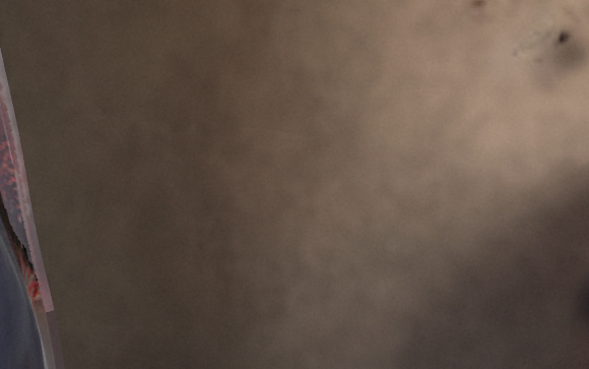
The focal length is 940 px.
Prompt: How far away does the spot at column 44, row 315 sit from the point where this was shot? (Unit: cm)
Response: 30.7 cm

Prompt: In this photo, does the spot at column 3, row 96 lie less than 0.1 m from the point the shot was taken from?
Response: no

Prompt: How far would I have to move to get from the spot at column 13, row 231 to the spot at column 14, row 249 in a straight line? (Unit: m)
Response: 0.008 m

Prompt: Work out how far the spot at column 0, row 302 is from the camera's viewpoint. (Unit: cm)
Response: 37.1 cm

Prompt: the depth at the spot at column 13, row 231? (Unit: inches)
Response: 11.5 in

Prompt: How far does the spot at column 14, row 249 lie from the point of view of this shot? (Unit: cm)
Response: 29.9 cm

